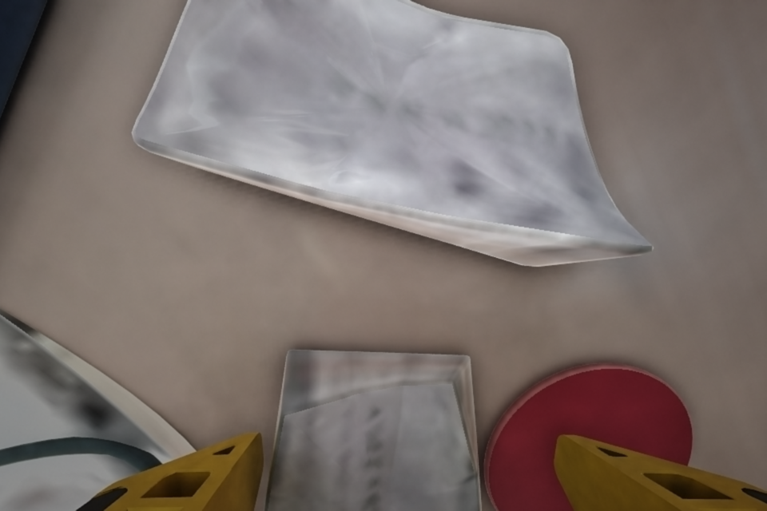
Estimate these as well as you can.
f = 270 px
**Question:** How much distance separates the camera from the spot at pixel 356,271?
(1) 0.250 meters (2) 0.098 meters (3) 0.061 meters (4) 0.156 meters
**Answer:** 2

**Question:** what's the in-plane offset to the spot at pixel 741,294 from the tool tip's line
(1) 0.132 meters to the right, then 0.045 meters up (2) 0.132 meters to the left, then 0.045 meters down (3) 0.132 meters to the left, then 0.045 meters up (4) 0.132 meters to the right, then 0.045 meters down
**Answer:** 1

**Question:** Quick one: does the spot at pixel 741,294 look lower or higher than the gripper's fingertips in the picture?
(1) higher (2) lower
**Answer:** 1

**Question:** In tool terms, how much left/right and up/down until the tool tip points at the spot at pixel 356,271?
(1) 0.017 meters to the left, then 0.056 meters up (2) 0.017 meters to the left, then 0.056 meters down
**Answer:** 1

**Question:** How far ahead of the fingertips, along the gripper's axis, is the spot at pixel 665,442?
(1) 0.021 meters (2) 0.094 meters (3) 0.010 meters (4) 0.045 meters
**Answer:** 1

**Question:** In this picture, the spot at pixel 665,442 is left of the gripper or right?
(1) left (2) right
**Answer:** 2

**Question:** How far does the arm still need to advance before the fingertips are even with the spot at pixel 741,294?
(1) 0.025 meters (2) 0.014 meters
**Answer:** 1

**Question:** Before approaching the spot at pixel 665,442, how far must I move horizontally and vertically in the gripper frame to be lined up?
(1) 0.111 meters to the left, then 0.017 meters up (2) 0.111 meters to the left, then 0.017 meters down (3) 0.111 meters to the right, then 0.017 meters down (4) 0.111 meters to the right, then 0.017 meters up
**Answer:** 3

